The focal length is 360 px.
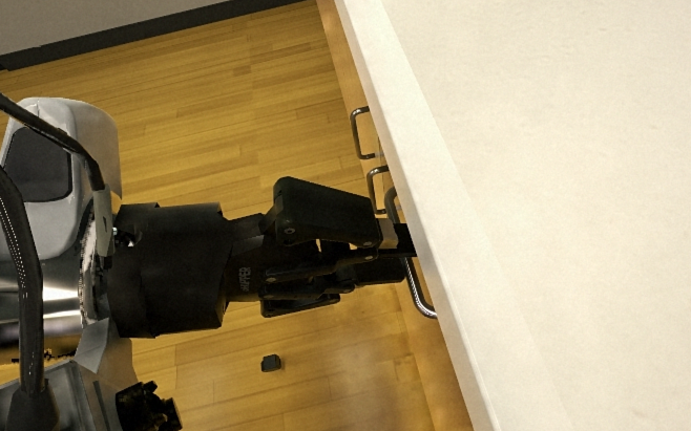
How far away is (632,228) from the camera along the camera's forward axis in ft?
0.386

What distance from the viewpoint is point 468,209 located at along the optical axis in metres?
0.130

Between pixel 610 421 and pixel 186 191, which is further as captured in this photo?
pixel 186 191

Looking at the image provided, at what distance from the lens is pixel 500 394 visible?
0.100 metres

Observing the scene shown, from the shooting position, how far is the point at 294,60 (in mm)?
1570

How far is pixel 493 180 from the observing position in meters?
0.135

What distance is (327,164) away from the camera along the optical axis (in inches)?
49.36

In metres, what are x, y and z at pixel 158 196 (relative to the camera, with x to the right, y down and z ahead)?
(-0.656, -0.066, 1.292)

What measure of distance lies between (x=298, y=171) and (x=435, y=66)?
1106 mm

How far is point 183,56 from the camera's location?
1703 millimetres

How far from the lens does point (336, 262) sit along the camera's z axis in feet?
0.678

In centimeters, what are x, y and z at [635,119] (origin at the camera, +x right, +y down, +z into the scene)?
(11.6, -3.8, 13.9)

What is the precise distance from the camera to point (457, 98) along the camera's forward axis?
0.159m

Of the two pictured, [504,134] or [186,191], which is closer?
[504,134]

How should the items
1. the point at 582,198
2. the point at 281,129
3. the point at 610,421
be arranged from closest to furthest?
the point at 610,421, the point at 582,198, the point at 281,129

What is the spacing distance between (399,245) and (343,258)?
0.127 ft

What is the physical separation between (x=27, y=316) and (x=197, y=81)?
5.655 feet

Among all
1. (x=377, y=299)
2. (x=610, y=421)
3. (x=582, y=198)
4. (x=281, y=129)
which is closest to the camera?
(x=610, y=421)

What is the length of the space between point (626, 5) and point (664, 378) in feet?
0.577

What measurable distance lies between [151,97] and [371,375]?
57.03 inches

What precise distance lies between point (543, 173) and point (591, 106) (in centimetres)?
4.2

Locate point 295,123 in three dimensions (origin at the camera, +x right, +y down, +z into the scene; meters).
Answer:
(-0.188, -0.351, 1.376)
